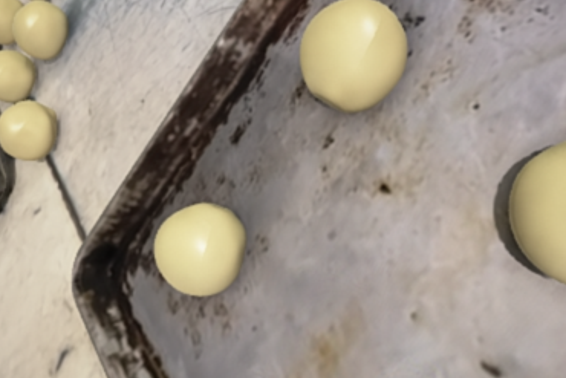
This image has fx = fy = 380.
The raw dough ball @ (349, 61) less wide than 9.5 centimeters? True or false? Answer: True.
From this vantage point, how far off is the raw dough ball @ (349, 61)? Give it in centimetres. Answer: 19.1
